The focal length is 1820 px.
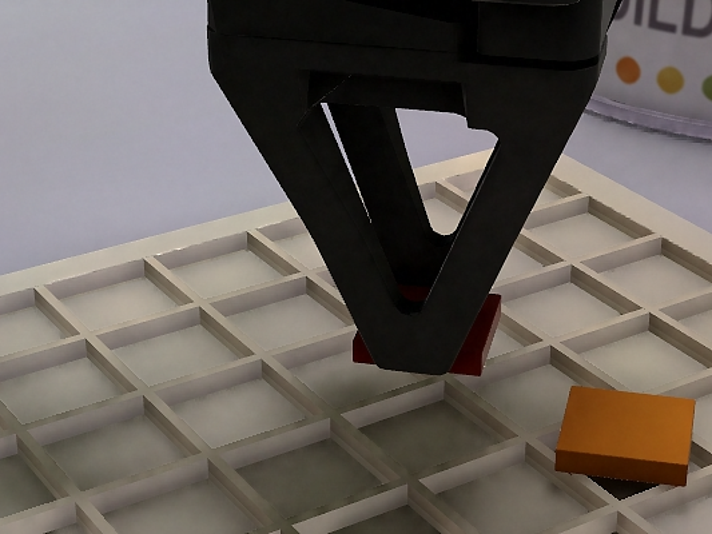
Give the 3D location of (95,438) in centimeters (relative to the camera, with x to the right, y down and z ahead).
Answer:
(-5.4, 3.6, 38.0)

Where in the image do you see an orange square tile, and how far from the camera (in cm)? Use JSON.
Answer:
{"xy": [643, 421], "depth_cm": 36.7}

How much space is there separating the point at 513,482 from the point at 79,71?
26.7 centimetres

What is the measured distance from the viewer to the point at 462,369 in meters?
0.35

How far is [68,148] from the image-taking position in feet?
1.72

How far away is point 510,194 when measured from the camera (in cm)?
32.1

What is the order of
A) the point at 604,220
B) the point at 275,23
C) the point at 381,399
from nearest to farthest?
the point at 275,23, the point at 381,399, the point at 604,220

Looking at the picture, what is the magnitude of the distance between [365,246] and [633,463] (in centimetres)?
6.9

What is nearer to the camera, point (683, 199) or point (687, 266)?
point (687, 266)

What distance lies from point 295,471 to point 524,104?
4.02 inches

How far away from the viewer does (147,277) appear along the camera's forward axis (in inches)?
17.52

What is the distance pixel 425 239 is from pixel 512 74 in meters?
0.08

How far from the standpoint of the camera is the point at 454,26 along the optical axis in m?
0.30

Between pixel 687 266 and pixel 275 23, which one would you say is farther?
pixel 687 266

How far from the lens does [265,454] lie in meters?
0.37

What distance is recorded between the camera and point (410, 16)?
302mm

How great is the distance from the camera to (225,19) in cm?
31.0

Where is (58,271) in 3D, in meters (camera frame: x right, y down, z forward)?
(-0.072, 0.001, 0.438)
